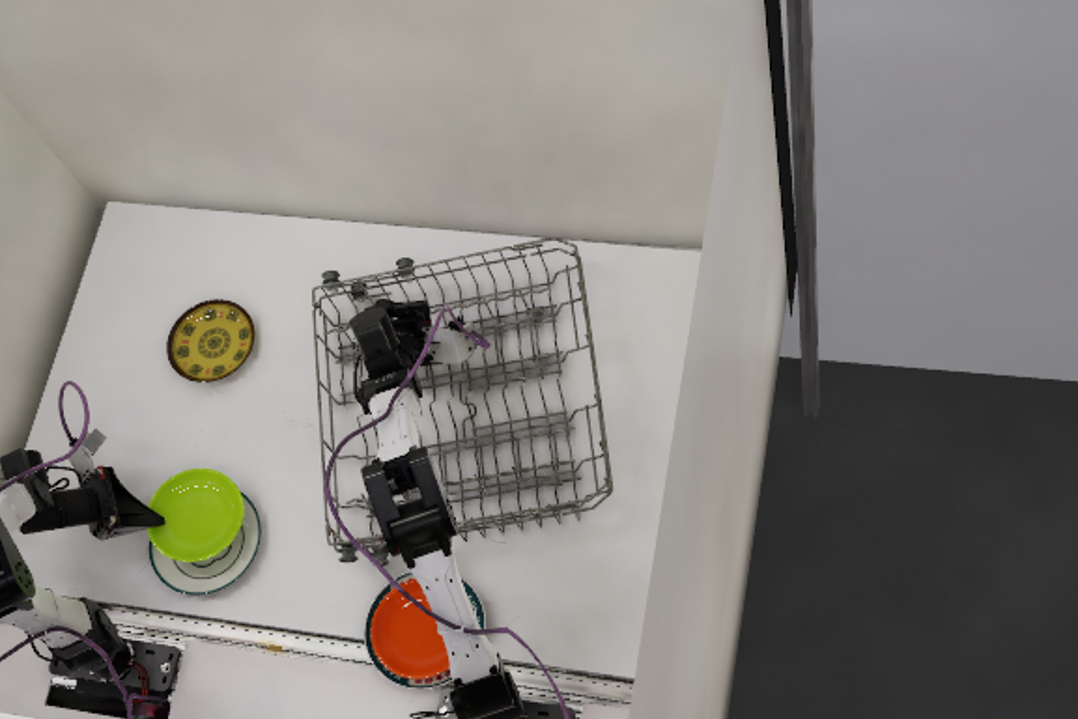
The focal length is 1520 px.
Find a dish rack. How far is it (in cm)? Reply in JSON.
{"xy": [408, 267], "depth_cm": 241.3}
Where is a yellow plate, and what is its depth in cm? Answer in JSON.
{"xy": [215, 350], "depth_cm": 251.8}
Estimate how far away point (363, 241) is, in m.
2.562
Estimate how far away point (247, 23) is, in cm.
210.8
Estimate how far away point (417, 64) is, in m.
2.130
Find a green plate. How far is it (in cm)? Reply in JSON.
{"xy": [208, 520], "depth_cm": 235.6}
